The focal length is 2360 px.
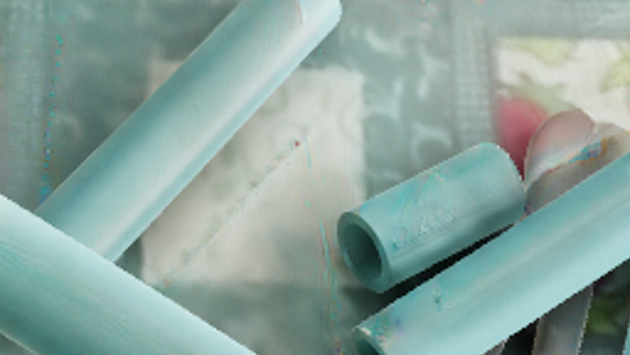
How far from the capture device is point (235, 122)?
0.566 metres

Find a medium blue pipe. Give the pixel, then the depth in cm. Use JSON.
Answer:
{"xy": [212, 77], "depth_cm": 56.3}

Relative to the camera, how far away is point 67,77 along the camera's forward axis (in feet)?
1.892

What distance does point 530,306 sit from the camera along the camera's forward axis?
1.806 ft

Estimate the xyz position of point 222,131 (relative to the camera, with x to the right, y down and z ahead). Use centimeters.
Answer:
(-2.2, -1.1, 56.2)

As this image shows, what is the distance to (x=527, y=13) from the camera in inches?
24.63

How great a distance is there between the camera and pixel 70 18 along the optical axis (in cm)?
58.5

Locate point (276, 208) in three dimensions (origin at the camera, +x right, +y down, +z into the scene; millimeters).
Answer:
(-9, 7, 576)

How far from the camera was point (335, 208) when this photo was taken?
58.1 cm

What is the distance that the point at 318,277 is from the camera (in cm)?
57.0

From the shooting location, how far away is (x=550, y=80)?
617 millimetres
